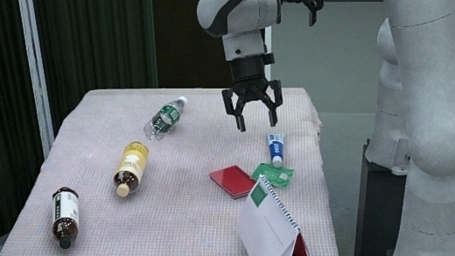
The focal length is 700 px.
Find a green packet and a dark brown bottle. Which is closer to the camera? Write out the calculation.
Green packet: at (278, 174), depth ≈ 172.5 cm
Dark brown bottle: at (68, 202), depth ≈ 156.4 cm
Comparison: 156.4 < 172.5
Answer: dark brown bottle
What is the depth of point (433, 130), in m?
1.099
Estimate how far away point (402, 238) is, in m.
1.306
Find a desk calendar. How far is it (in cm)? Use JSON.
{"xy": [278, 231], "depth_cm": 132.1}
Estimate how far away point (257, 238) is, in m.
1.375
